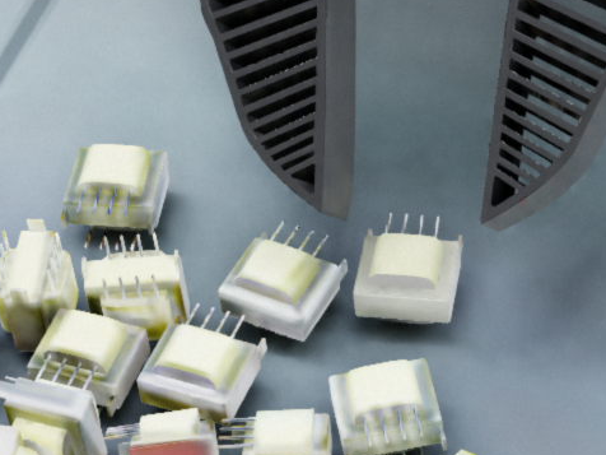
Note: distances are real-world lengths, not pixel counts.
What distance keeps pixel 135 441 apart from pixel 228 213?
0.07 m

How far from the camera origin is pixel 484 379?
1.582 ft

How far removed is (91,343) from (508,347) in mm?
76

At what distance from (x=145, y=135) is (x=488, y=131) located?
0.07 m

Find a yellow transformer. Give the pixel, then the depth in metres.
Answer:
(402,284), 0.484 metres

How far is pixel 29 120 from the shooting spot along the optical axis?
538mm

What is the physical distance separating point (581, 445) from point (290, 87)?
0.265 feet

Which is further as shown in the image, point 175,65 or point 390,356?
point 175,65

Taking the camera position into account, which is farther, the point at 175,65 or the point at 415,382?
the point at 175,65

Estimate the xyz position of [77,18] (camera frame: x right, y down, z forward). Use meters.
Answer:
(-0.047, -0.043, 0.557)

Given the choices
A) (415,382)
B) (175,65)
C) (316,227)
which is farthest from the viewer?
(175,65)

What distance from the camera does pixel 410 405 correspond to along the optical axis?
0.46 meters

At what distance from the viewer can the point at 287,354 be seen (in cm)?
49.1

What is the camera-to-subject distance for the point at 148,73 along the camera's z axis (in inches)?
21.42

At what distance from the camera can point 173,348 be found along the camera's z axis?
0.48 metres

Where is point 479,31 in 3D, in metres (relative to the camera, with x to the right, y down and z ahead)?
(0.036, -0.040, 0.543)

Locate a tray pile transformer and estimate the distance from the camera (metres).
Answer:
(149, 454), 0.457 metres

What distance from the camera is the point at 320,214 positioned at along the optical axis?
1.684ft

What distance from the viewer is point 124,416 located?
0.48 meters
